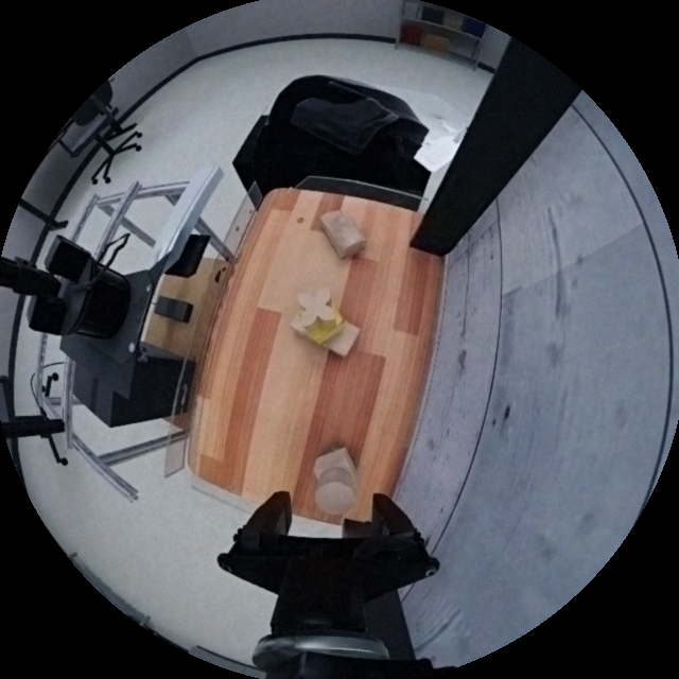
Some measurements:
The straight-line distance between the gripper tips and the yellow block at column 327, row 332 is 13.0 centimeters.
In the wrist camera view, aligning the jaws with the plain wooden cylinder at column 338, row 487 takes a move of 0.5 centimeters right and 0.9 centimeters up.
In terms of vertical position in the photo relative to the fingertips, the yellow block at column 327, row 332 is further up.
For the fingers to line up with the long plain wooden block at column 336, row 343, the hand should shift 0.3 centimeters right.
